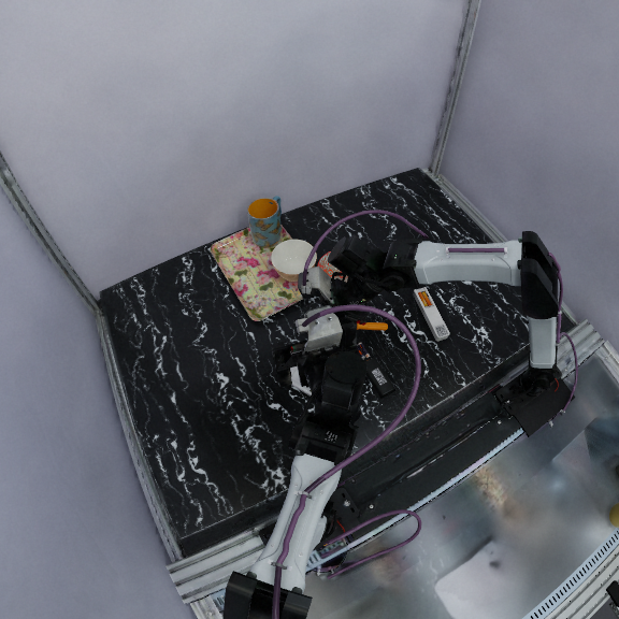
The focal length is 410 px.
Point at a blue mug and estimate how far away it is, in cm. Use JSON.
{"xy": [265, 219], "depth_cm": 101.3}
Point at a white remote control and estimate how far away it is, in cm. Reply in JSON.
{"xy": [435, 321], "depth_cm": 98.8}
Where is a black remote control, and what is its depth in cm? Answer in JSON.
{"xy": [378, 379], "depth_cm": 90.6}
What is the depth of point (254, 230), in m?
1.052
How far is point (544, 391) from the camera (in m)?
0.908
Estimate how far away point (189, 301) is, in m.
1.009
